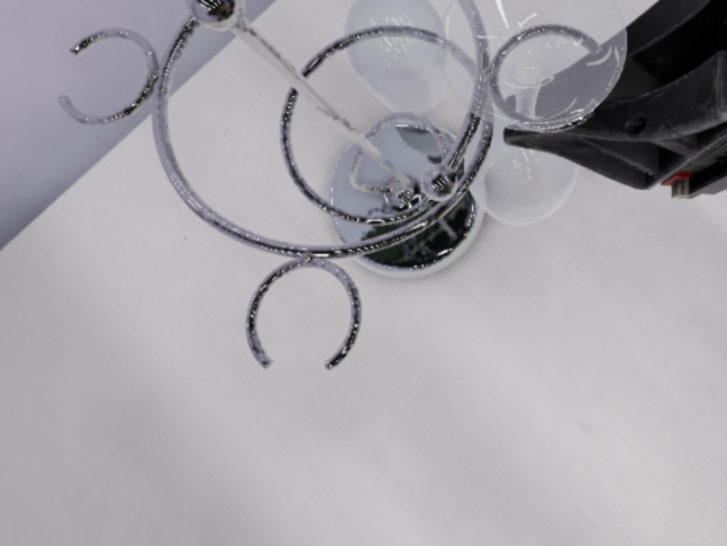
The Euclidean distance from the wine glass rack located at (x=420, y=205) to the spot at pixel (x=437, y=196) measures 11.0 cm.
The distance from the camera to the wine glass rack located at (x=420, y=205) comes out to 26.7 cm.
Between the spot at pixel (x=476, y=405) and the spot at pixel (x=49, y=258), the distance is 45.0 cm.
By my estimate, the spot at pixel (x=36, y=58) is 45.6 cm from the camera.
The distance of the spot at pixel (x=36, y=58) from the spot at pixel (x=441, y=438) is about 48.0 cm.
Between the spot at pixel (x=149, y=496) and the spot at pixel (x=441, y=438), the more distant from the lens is the spot at pixel (x=149, y=496).
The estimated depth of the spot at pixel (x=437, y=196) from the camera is 15.9 cm.
